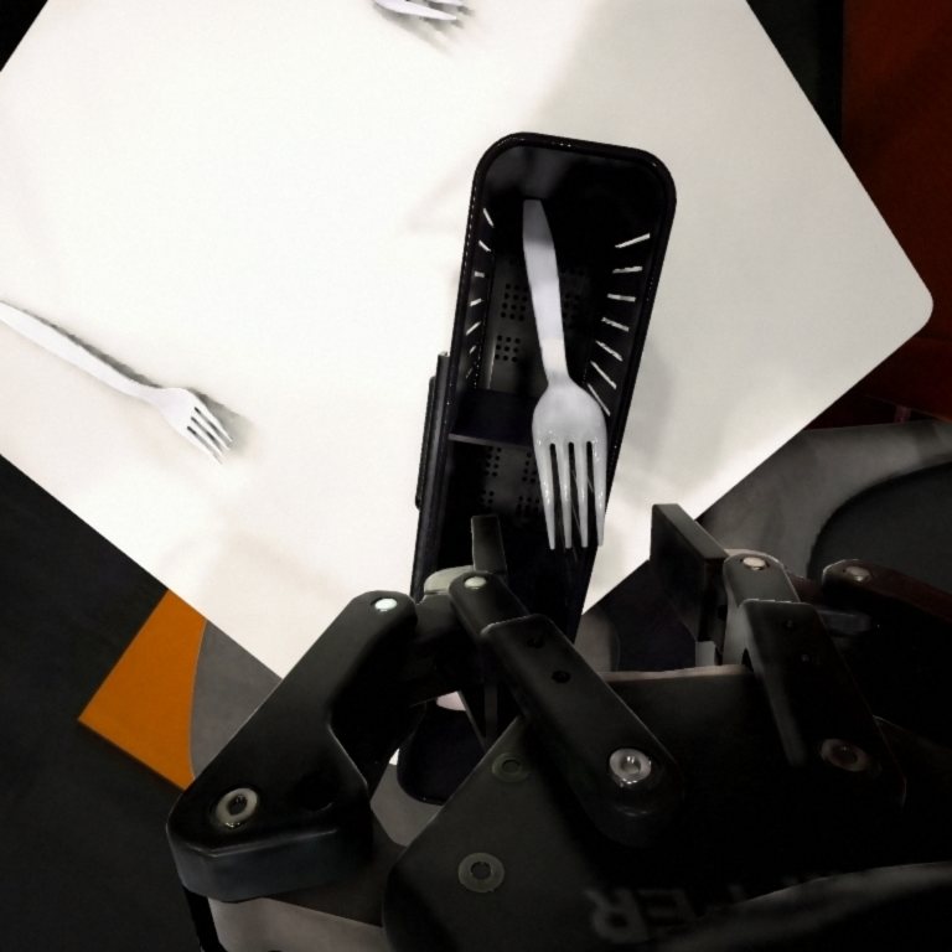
For the fingertips to be even with the white fork at (563, 414), the arm must advance 41 millimetres.
For a straight-on approach to the point at (627, 82), shift the end effector 46 millimetres right and 155 millimetres up.
The gap between the jaw tips and the point at (669, 433) is about 160 millimetres.
The gripper's remaining advance to be level with the point at (627, 82) is 145 millimetres.
In my own camera frame, to point at the white fork at (563, 414) I have to go up.
To center the point at (683, 358) on the tool axis, the gripper moves 83 millimetres right and 34 millimetres up.
The z-distance from the camera to the point at (683, 358) is 294 millimetres.
